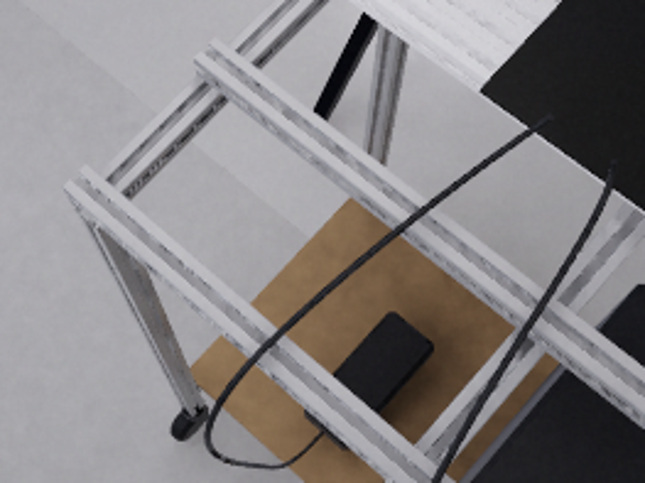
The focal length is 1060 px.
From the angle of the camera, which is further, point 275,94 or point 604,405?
point 604,405

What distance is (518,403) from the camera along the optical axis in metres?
1.106

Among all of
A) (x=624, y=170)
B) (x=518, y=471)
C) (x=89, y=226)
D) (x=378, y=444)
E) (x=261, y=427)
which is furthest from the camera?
(x=261, y=427)

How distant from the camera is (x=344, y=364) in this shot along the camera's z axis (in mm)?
1080

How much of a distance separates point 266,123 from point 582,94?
0.179 meters

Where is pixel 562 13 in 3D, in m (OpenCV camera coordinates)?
(0.138, -0.132, 0.631)

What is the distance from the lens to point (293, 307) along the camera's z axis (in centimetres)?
113.5

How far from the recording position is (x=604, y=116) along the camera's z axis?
1.999 feet

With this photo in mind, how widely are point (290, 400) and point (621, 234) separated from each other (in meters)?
0.549

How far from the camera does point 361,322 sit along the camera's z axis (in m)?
1.132

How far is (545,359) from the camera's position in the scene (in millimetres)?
1123

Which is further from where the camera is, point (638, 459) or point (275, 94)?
point (638, 459)

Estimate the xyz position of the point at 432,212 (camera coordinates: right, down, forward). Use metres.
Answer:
(0.060, -0.016, 0.593)

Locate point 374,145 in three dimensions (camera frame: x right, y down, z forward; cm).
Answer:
(5.1, -9.6, 107.5)

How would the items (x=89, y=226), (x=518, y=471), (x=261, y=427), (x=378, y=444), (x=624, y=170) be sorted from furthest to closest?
1. (x=261, y=427)
2. (x=518, y=471)
3. (x=89, y=226)
4. (x=624, y=170)
5. (x=378, y=444)

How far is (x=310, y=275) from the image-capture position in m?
1.148

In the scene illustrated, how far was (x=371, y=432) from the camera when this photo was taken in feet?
1.828

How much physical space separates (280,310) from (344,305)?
0.068 metres

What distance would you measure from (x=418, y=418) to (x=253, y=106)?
56.5 cm

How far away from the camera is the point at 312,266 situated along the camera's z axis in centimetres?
115.2

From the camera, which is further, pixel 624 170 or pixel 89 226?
pixel 89 226

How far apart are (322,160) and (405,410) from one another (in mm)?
550
